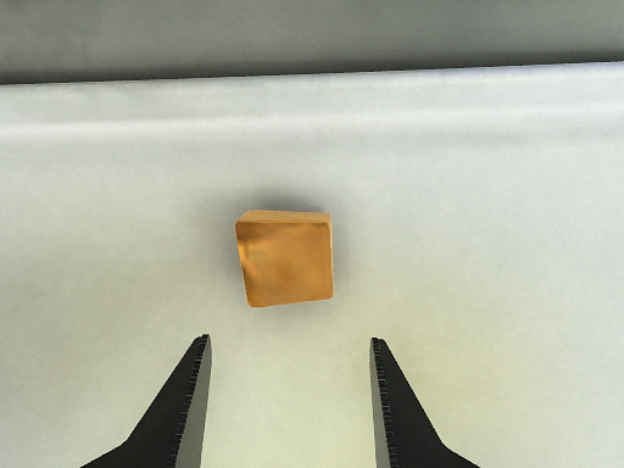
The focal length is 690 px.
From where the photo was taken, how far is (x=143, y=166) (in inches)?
6.04

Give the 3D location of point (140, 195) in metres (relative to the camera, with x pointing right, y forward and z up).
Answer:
(-0.038, 0.155, 0.009)

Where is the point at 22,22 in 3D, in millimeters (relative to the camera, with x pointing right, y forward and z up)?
(-66, 157, 48)

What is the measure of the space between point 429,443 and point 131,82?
9.9cm

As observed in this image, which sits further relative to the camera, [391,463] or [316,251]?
[316,251]

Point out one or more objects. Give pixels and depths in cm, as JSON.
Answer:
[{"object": "orange-brown food cube", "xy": [300, 258], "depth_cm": 14.1}]

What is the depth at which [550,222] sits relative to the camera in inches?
6.14

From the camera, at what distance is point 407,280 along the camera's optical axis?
159 mm

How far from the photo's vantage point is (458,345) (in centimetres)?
16.2

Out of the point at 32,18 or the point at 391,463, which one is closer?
the point at 391,463

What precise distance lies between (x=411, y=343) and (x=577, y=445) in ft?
0.16

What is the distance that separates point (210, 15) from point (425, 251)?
7.3 centimetres

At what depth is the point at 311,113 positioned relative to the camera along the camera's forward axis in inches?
5.95

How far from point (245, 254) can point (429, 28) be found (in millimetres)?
67

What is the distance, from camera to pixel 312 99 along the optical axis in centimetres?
15.0

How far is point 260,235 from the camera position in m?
0.14

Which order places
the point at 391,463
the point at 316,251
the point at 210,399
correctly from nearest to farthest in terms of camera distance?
the point at 391,463 → the point at 316,251 → the point at 210,399

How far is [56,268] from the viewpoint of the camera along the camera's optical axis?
159 millimetres
